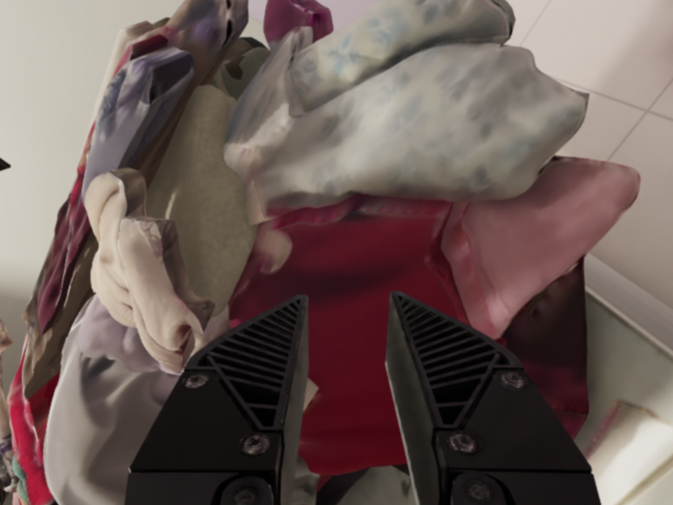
What is the distance between the camera and the cream garment seen at column 128, row 251?
A) 21.8 cm
B) 67.6 cm
C) 38.4 cm
D) 12.3 cm
A)

How far does the camera sit from the pale floral cloth seen at column 483, row 125?
A) 11.3 cm
B) 24.7 cm
C) 5.2 cm
B)

How much deeper does pixel column 233, row 185 sit in the image than pixel column 201, row 471?
A) 19.4 cm
B) 13.8 cm
A)

Please estimate how far the pale floral cloth seen at column 483, row 125 lies from pixel column 376, row 309.
A) 3.1 cm
B) 11.5 cm
C) 7.4 cm
D) 4.8 cm
B)

Now find how far pixel column 492, row 303 is from pixel column 531, row 98.
A) 11.4 cm
B) 7.3 cm
A)

Let me check the distance from the cream garment seen at column 128, row 251 to pixel column 233, row 185.
A) 5.0 cm
B) 10.8 cm
C) 7.4 cm
C)

Please tell me the depth of pixel column 352, row 106 as seen from the camera.
A) 27.6 cm
B) 18.0 cm
C) 64.8 cm
D) 42.3 cm
A)

What is the distance between the camera and pixel column 531, row 98?
A) 25.0 cm
B) 37.4 cm
A)

